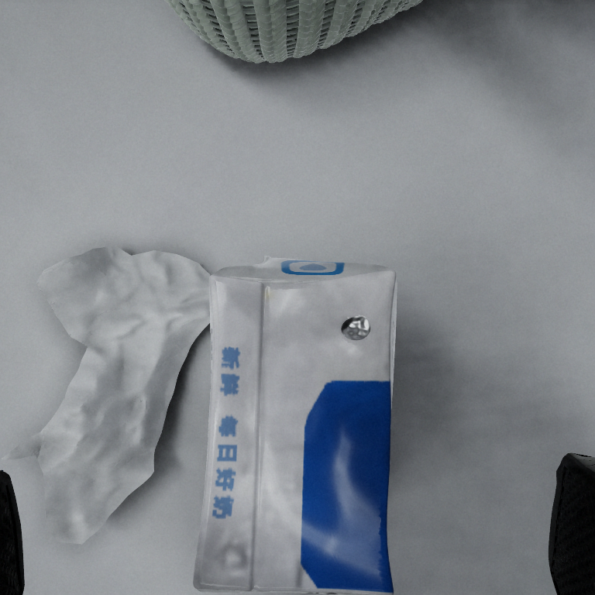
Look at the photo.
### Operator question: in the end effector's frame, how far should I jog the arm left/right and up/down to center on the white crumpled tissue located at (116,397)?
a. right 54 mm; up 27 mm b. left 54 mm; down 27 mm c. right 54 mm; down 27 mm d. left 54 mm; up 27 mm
b.

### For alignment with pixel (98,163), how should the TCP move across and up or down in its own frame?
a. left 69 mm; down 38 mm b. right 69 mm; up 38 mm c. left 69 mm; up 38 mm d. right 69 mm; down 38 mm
c.

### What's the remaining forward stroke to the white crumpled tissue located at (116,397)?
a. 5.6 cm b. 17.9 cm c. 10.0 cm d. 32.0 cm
c.

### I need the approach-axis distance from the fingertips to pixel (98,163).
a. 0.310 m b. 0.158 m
b.

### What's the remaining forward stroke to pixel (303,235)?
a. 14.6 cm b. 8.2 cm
a.

